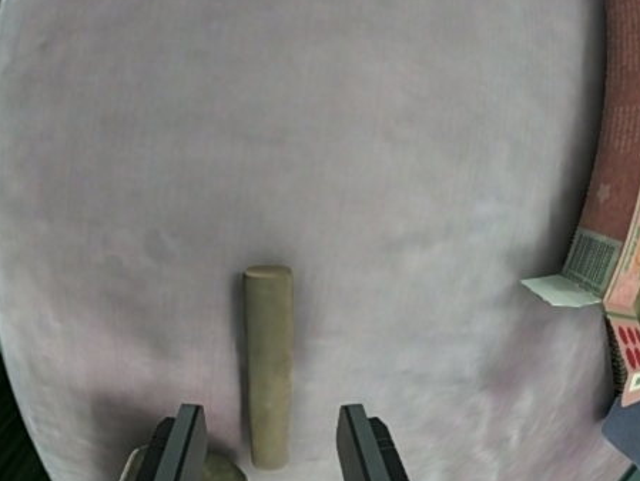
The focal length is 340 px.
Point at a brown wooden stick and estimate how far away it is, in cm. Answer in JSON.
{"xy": [267, 320], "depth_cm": 11.2}
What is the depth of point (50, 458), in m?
0.151
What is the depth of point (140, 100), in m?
0.110
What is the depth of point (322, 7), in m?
0.104
